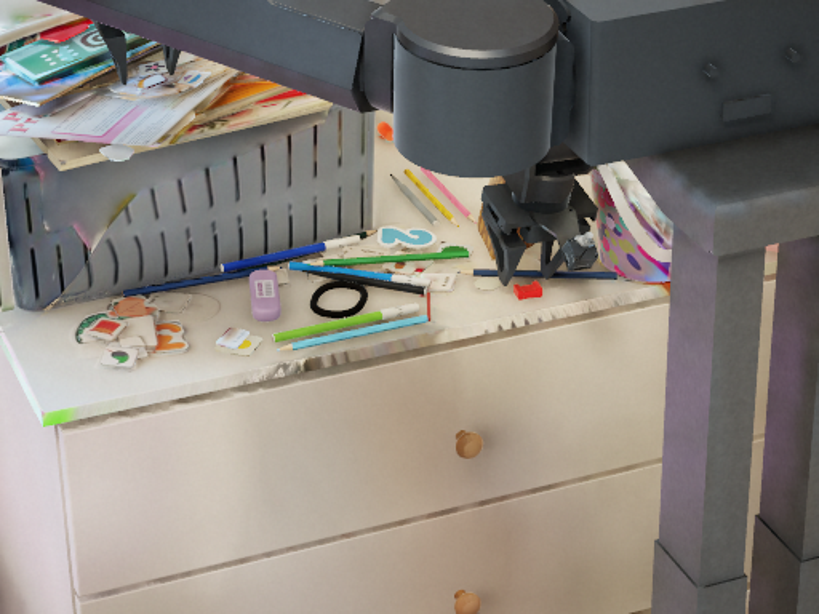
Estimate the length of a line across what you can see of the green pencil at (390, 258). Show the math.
Real span ~ 17.0 cm
Opposite edges: (307, 264), (468, 254)
Span in pixels = sqrt((468 - 307)**2 + (264 - 254)**2) = 161 px
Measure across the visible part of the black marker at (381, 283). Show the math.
Real span ~ 13.5 cm
Opposite edges: (302, 270), (427, 291)
Span in pixels = sqrt((427 - 302)**2 + (291 - 270)**2) = 127 px
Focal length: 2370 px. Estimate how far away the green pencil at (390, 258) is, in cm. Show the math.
Depth = focal length * real span / span in pixels = 2370 * 17.0 / 161 = 250.2 cm
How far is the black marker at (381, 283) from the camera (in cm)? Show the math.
Depth = focal length * real span / span in pixels = 2370 * 13.5 / 127 = 251.9 cm
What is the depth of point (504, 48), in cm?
169.5
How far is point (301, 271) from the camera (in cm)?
244.7
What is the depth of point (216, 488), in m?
2.326
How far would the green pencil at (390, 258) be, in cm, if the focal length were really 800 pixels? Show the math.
Depth = focal length * real span / span in pixels = 800 * 17.0 / 161 = 84.5 cm
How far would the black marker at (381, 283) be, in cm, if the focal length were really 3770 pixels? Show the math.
Depth = focal length * real span / span in pixels = 3770 * 13.5 / 127 = 400.7 cm
